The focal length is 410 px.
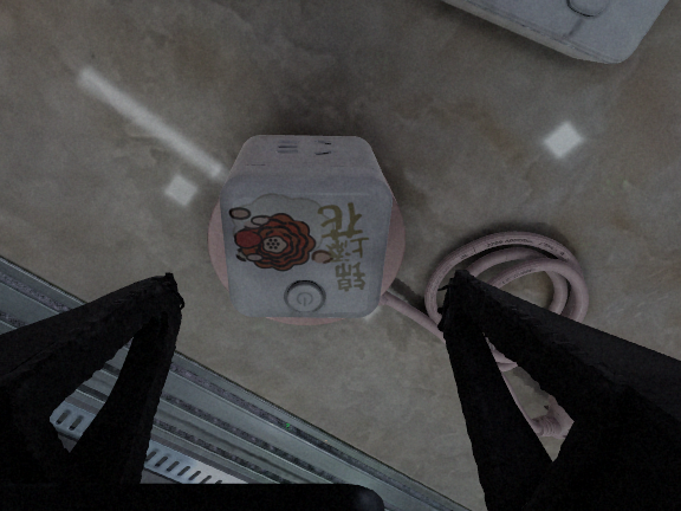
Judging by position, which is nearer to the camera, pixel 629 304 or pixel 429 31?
pixel 429 31

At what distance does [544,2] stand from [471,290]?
0.408 ft

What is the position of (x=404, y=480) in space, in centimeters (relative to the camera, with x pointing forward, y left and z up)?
(37.3, -5.6, -20.3)

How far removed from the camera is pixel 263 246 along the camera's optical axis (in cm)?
13.8

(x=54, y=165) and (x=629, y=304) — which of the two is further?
(x=629, y=304)

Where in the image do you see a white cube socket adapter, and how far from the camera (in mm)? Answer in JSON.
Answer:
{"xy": [341, 196], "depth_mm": 130}

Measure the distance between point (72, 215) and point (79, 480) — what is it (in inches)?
7.66

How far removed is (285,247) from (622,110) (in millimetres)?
188

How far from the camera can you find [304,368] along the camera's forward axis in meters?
0.29

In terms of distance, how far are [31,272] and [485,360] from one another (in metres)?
0.26

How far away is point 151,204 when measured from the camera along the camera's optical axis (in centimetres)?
22.0

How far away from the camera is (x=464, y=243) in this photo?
24.7 centimetres

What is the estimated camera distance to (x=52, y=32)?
6.88 inches

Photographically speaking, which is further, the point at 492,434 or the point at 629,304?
the point at 629,304

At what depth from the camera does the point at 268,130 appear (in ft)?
0.67

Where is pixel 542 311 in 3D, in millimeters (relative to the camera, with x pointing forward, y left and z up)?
(86, -41, -11)

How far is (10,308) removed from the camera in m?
0.25

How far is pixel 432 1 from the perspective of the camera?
0.18m

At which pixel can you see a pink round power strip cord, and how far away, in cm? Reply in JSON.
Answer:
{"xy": [532, 259], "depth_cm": 24.7}
